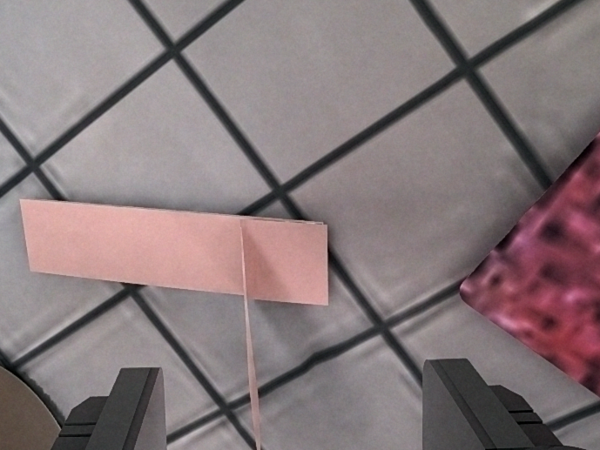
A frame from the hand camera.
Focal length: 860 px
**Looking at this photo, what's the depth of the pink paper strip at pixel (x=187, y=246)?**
0.193 meters

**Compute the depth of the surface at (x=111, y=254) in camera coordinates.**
0.199 meters

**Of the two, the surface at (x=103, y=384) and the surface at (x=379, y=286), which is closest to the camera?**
the surface at (x=379, y=286)

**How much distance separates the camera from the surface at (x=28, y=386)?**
0.227 meters

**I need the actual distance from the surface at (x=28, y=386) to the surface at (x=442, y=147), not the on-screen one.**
0.128 meters

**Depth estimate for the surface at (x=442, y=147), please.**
0.173 meters

